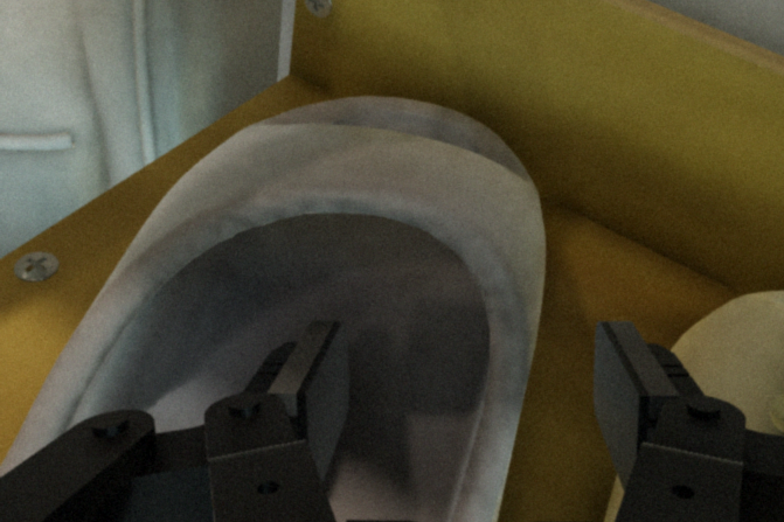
Question: Tell me the sideways offset of the spot at <132, 171> relative to the end effector. No need to be exact.
Answer: Left 9 in.

Question: How far to go forward till I'm level with the spot at <373, 352>? No need to be exact.
Answer: ~1 in.

Question: How far left or right of the fingertips is the spot at <373, 352>? No need to be exact.
Answer: Left 1 in.

